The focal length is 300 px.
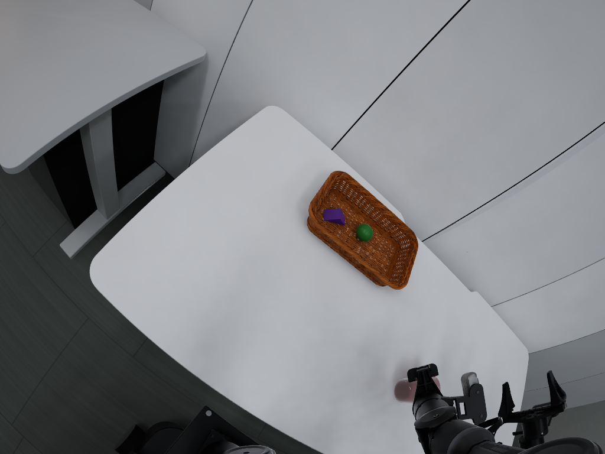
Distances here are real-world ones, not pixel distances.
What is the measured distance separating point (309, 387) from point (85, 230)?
1.085 metres

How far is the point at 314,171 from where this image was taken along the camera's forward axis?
0.778 m

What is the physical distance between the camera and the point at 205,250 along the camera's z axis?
1.844ft

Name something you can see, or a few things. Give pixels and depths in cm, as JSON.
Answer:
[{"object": "brown basket", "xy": [342, 247], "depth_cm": 64.0}]

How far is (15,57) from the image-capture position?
18.99 inches

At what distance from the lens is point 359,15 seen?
56.5 cm

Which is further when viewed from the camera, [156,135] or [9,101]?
[156,135]

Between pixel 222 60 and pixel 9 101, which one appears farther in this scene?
pixel 222 60

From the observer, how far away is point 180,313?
49.2 cm

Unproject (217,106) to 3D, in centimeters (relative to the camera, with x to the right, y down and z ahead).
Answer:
(-28.5, -40.4, 94.2)

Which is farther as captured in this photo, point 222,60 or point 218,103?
point 218,103

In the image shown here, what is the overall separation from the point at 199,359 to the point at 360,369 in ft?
1.108

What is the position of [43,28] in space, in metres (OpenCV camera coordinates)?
(-0.805, -0.616, 0.554)

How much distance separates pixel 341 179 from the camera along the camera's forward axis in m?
0.741

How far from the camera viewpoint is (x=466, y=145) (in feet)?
2.126

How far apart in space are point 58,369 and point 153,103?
3.529 feet

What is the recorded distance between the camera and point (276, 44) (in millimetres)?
705

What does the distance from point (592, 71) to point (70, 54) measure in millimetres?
1274
